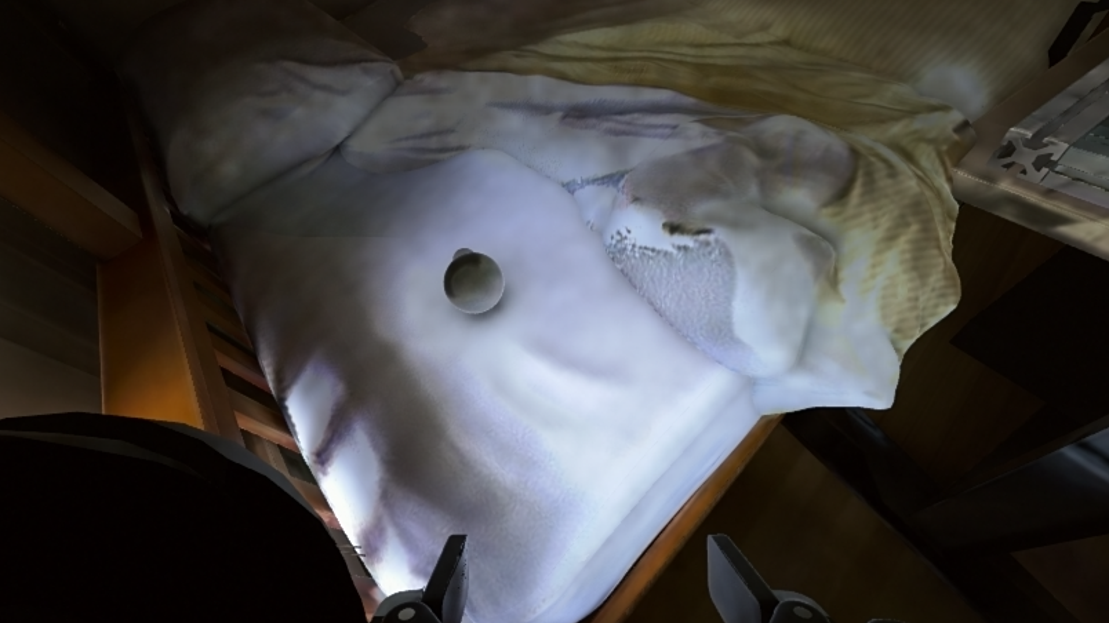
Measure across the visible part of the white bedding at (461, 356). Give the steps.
Actual size ~ 35.8 cm
Opposite edges: (322, 492), (591, 230)
Apparent size = sqrt((591 - 322)**2 + (492 - 230)**2) = 376 px
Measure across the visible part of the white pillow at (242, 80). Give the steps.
Actual size ~ 37.3 cm
Opposite edges: (151, 146), (332, 17)
Apparent size = sqrt((332 - 151)**2 + (146 - 17)**2) = 222 px
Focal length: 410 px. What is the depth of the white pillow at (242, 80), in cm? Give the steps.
Depth = focal length * actual size / apparent size = 410 * 37.3 / 222 = 68.9 cm
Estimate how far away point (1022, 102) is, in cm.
40.5
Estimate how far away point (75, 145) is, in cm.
90.2
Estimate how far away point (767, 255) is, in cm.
30.4
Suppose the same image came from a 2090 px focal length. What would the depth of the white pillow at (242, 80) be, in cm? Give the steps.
Depth = focal length * actual size / apparent size = 2090 * 37.3 / 222 = 351.2 cm
